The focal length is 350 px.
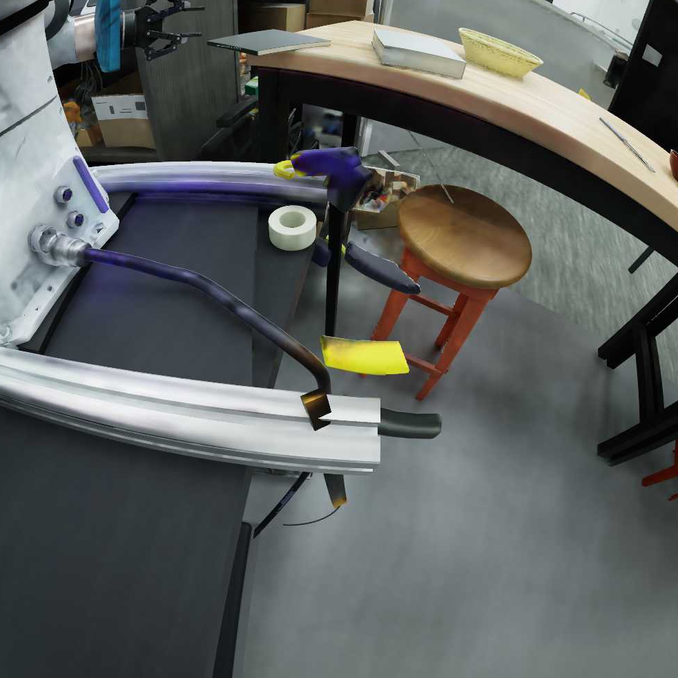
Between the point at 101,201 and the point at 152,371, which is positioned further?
the point at 101,201

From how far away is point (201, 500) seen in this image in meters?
0.189

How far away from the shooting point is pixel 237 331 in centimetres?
24.2

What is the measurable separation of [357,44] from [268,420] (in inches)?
29.14

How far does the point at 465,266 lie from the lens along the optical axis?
64.8 centimetres

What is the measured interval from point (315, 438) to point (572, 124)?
0.681 meters

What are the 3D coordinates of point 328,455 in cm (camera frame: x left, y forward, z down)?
(0.5, 17.7, 6.1)

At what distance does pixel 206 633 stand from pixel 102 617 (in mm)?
74

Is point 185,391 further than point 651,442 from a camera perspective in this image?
No

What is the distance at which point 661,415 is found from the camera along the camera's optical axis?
0.801 m

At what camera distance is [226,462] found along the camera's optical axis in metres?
0.204

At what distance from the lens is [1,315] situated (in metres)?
0.198

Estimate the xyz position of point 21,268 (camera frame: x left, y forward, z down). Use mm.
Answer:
(265, 200, -58)

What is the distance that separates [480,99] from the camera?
43.5cm

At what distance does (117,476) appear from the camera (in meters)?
0.189

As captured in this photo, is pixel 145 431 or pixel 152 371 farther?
pixel 152 371

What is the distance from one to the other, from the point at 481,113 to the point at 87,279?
595mm
